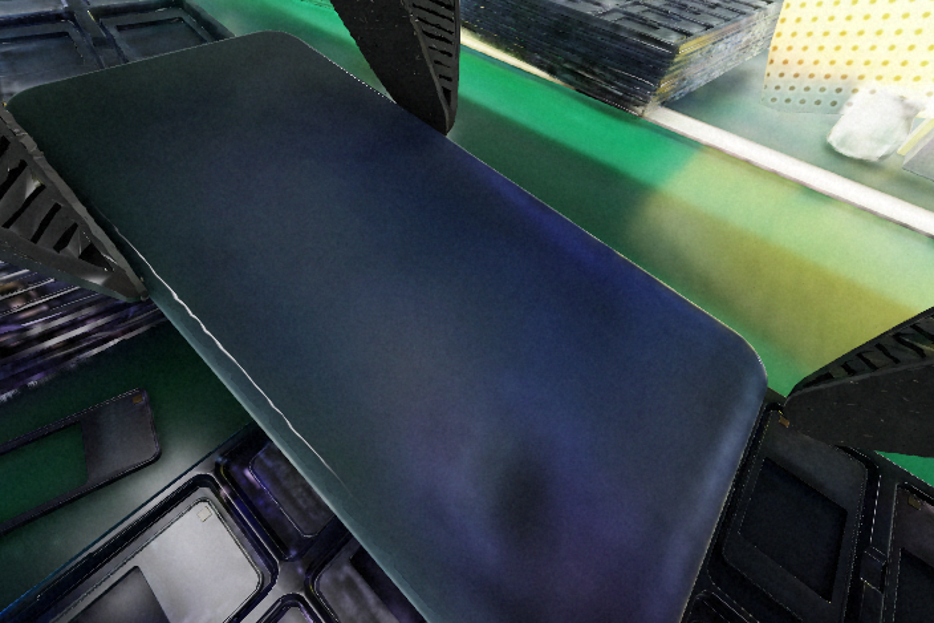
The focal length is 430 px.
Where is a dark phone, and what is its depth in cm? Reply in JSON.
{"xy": [515, 449], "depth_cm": 6.6}
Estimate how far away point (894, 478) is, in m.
0.24
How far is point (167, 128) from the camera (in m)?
0.10
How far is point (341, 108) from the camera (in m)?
0.11
